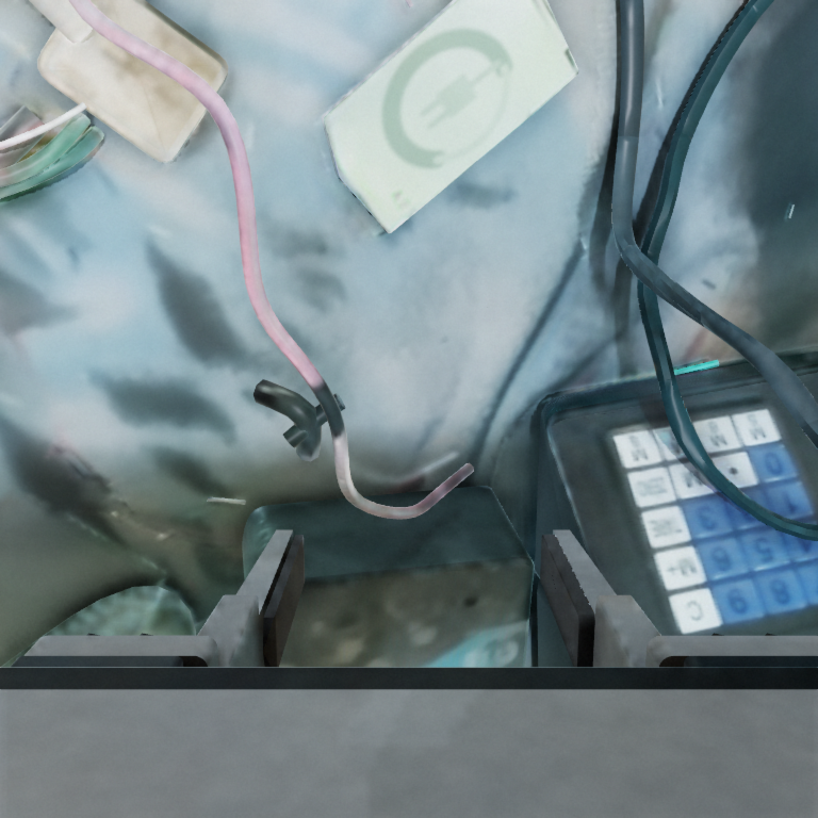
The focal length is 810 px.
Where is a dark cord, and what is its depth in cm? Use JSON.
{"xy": [648, 310], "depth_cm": 23.7}
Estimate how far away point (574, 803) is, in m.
0.080
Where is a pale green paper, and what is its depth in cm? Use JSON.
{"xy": [487, 97], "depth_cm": 21.8}
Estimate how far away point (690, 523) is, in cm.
24.4
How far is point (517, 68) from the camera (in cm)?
21.7
